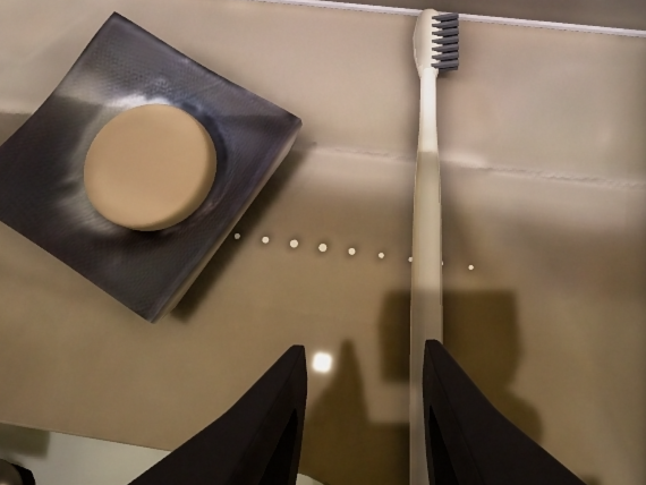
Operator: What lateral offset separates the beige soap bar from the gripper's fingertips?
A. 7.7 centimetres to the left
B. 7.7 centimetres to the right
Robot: A. 7.7 centimetres to the left
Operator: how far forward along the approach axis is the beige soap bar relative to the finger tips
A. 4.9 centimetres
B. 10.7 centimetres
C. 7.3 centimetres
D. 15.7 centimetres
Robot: C. 7.3 centimetres
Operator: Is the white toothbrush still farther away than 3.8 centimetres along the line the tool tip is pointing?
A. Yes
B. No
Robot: A. Yes
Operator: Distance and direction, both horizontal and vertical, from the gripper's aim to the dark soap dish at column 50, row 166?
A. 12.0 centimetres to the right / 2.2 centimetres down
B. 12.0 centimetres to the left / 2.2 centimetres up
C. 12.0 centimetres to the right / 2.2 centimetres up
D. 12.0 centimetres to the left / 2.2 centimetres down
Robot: B. 12.0 centimetres to the left / 2.2 centimetres up
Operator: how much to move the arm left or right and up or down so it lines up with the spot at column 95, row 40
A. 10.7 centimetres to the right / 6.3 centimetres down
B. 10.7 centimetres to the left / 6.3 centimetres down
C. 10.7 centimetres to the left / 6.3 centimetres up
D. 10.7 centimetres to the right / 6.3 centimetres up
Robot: C. 10.7 centimetres to the left / 6.3 centimetres up
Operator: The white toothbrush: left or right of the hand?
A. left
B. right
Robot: B. right
